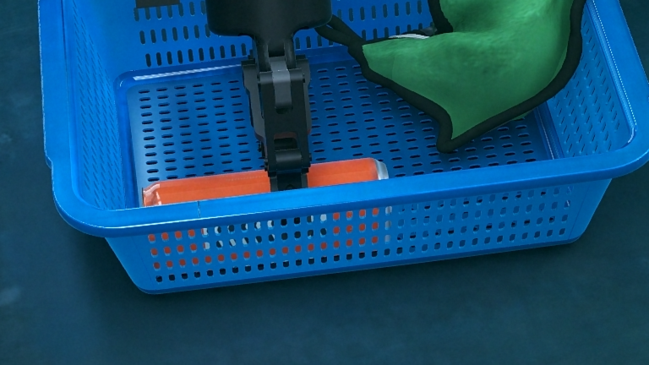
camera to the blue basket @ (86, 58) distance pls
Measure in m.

1.25 m.

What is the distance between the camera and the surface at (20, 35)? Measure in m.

1.37 m.

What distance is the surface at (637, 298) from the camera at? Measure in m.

1.19 m.

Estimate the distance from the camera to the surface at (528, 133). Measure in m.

1.28 m.

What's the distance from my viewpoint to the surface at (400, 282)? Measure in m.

1.20 m.

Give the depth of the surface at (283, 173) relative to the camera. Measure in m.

1.15 m.

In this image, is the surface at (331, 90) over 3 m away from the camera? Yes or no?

No.

